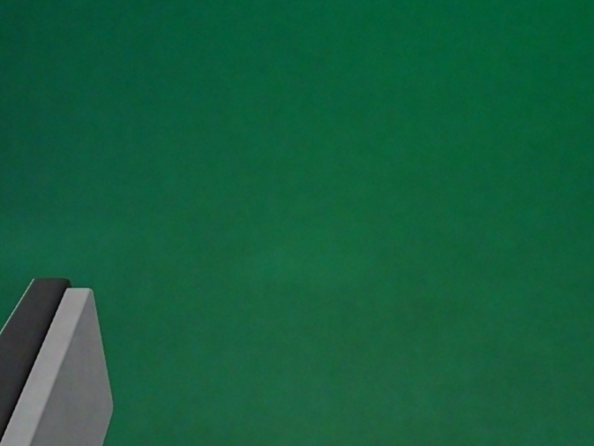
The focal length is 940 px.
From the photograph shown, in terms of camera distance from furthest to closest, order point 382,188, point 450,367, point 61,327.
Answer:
point 382,188, point 450,367, point 61,327

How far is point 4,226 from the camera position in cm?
39.9

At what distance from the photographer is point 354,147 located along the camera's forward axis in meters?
0.40

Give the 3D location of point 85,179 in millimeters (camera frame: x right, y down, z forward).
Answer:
(-89, -18, 404)

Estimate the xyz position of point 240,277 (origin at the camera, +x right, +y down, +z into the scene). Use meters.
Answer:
(-0.023, 0.022, 0.387)

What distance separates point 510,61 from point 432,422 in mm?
161

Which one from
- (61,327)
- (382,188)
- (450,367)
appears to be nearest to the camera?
(61,327)

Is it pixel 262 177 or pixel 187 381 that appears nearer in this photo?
pixel 187 381

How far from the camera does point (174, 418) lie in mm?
370

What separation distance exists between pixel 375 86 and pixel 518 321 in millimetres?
119

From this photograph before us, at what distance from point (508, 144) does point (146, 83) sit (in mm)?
159

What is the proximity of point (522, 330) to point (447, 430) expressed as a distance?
0.05 m

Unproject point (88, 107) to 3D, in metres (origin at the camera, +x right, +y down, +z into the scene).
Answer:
(-0.090, -0.050, 0.414)

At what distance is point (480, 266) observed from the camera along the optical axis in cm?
38.3

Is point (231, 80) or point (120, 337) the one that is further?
point (231, 80)

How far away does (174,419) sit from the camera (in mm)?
370

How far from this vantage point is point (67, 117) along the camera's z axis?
0.41 meters

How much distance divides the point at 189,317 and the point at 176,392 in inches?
1.20

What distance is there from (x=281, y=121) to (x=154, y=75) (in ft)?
0.20

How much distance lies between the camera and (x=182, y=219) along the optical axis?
0.40m

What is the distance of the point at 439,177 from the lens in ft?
1.30

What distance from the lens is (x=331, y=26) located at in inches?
16.57

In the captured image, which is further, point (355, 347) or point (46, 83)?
point (46, 83)
